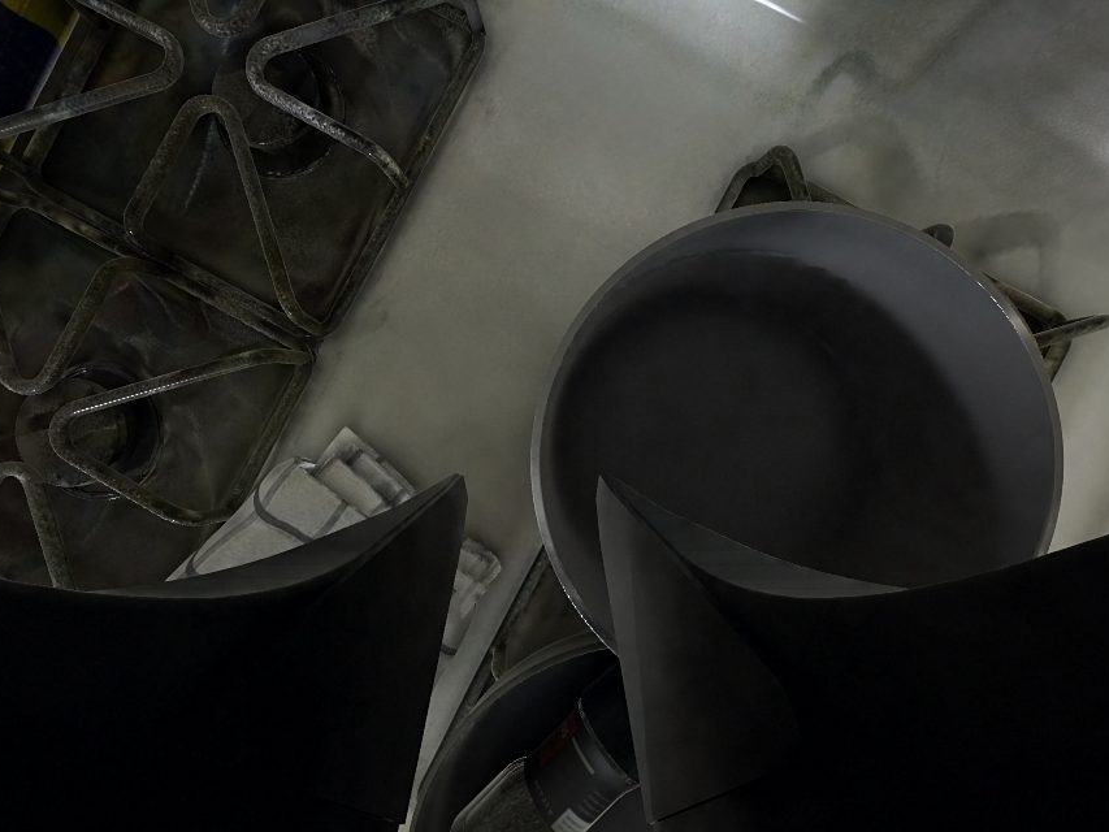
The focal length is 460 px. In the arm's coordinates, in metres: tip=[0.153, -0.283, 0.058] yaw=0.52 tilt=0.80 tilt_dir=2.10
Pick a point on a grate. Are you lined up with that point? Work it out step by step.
Grate: at (111, 11)
Where the gripper would land if lowered vertically: (533, 476)
Error right in the picture: about -0.229 m
Error up in the picture: about 0.237 m
Picture right, in the arm's axes = (cos(yaw), sin(yaw)) = (cos(0.52), sin(0.52)) = (0.868, 0.497)
Picture up, in the arm's axes = (-sin(yaw), cos(yaw)) = (-0.497, 0.868)
Move = error right * picture right + error up * picture up = -0.229 * (0.868, 0.497) + 0.237 * (-0.497, 0.868) = (-0.317, 0.092) m
Target = tip + move = (0.153, -0.283) + (-0.317, 0.092) = (-0.164, -0.191) m
Length of the move = sqrt((-0.317)^2 + 0.092^2) = 0.330 m
Lined up (within 0.02 m)? 0.330 >= 0.02, so no
